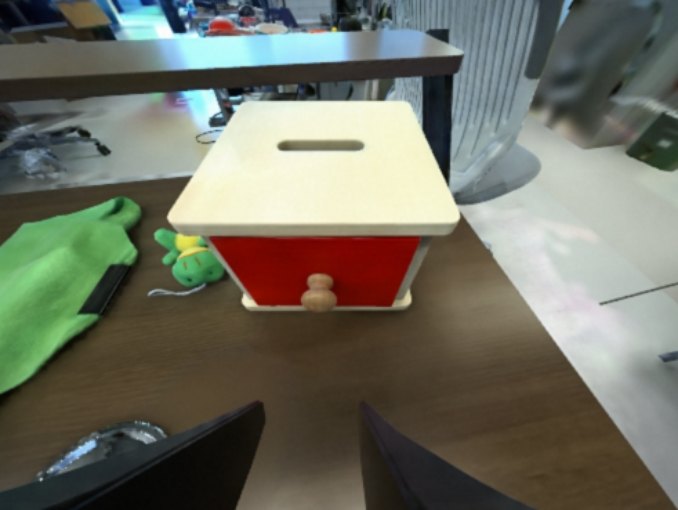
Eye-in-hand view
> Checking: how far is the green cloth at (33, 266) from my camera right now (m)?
0.198 m
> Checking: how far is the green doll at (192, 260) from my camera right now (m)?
0.194 m
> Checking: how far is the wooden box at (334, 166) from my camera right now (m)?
0.137 m
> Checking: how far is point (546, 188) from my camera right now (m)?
1.441 m
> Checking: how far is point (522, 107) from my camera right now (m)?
0.470 m
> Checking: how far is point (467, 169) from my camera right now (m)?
0.606 m
